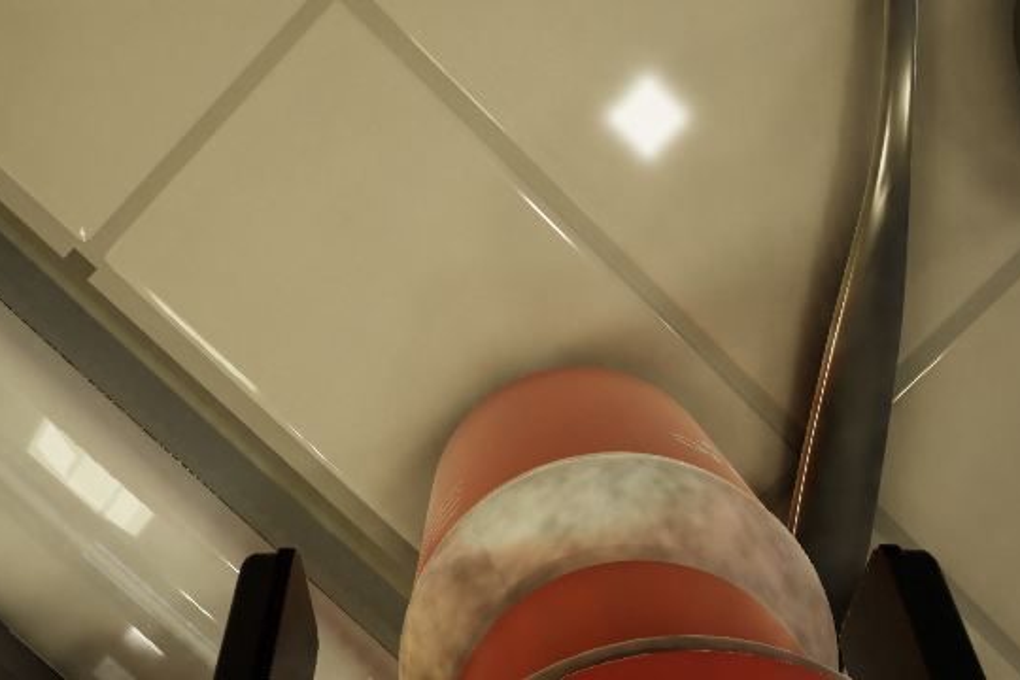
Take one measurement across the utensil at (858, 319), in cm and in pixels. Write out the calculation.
Physical size ≈ 1.1 cm
Edges: (833, 315), (902, 327)
Apparent size = √((902 - 833)² + (327 - 315)²) = 70 px
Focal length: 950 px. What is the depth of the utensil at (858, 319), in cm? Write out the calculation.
Depth = focal length × physical size / apparent size = 950 × 1.1 / 70 = 14.9 cm
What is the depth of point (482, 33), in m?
0.15
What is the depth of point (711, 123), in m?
0.15
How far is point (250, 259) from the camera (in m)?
0.15
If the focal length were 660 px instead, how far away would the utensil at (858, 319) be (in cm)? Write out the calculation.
Depth = focal length × physical size / apparent size = 660 × 1.1 / 70 = 10.4 cm
